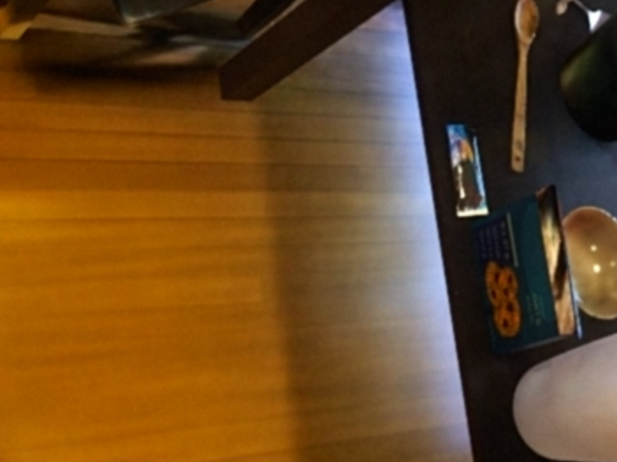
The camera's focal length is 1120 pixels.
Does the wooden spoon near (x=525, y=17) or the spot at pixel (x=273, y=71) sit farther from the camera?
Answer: It's the spot at pixel (x=273, y=71).
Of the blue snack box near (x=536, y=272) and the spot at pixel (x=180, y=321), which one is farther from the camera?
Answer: The spot at pixel (x=180, y=321) is further.
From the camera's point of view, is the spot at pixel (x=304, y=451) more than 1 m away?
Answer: Yes
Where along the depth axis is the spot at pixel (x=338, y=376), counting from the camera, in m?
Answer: About 2.3 m from the camera.
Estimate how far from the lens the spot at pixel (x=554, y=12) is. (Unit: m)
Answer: The camera is 1.8 m from the spot at pixel (x=554, y=12).
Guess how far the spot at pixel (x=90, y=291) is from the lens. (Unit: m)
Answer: That's 2.1 m.
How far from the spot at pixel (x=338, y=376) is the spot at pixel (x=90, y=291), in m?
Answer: It's about 0.5 m.
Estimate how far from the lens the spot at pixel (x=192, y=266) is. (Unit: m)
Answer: The camera is 2.2 m from the spot at pixel (x=192, y=266).
